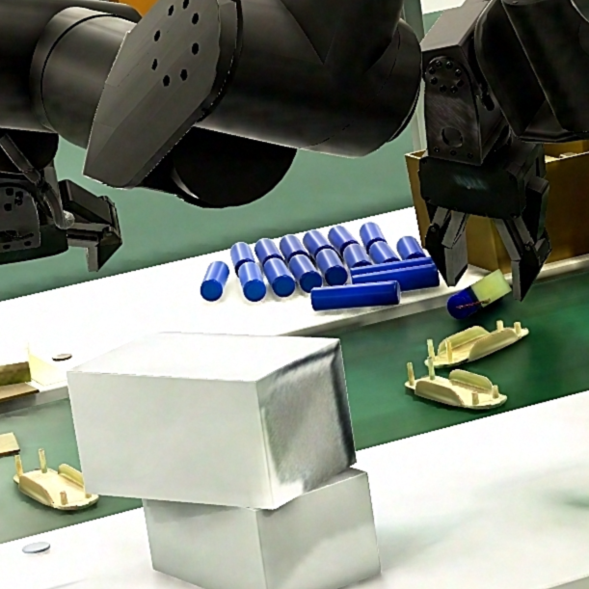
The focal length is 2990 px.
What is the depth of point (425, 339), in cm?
223.5
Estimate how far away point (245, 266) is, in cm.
242.5
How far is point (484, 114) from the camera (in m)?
2.178
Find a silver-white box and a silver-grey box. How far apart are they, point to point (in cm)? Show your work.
Silver-white box: pixel (269, 418), depth ≈ 164.1 cm
Silver-grey box: pixel (330, 557), depth ≈ 168.4 cm
Gap in the image plane ≈ 8.7 cm
Depth gap = 168.4 - 164.1 = 4.3 cm
Distance = √(gap in the image plane² + depth gap²) = √(8.7² + 4.3²) = 9.7 cm
